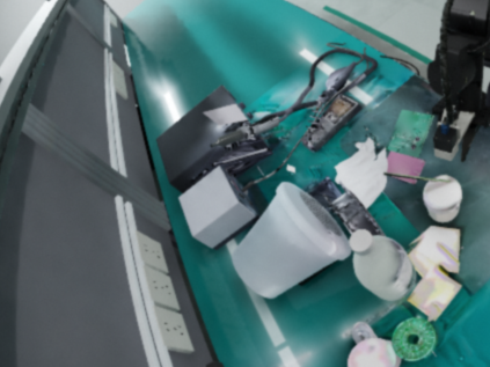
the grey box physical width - 0.17 m.
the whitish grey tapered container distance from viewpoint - 0.53 m.
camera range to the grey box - 0.69 m.
